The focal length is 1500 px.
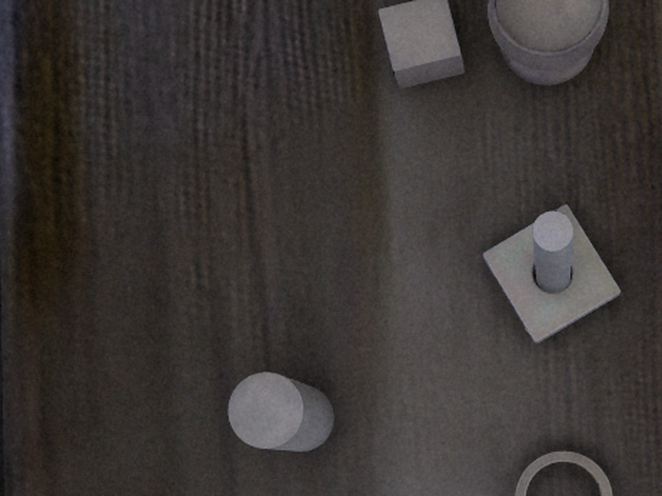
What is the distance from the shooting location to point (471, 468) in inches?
25.31

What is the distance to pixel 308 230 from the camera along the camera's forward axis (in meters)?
0.668

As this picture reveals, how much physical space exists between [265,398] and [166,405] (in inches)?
4.27

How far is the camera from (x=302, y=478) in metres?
0.652

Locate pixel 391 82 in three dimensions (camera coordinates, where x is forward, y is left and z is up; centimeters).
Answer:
(67.3, -2.7, 7.4)

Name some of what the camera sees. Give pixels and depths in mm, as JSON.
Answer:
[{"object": "thick cylinder", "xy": [262, 399], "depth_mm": 569}, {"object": "cube block", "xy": [425, 55], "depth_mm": 642}, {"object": "egg cup", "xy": [544, 73], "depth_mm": 657}, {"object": "thin cylinder", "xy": [546, 237], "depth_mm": 535}]

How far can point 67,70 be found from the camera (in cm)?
69.5

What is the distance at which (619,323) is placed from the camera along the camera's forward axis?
64.3cm

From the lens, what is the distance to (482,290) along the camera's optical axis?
65.4cm

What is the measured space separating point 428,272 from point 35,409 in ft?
0.610

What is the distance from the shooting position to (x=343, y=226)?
666mm

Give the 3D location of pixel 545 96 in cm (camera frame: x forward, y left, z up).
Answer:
(66.3, -9.5, 6.7)

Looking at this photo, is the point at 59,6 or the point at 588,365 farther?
the point at 59,6

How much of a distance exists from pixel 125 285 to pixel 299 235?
8.2cm

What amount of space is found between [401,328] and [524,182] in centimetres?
8.4

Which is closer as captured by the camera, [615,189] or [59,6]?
[615,189]

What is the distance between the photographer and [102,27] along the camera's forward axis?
695 mm
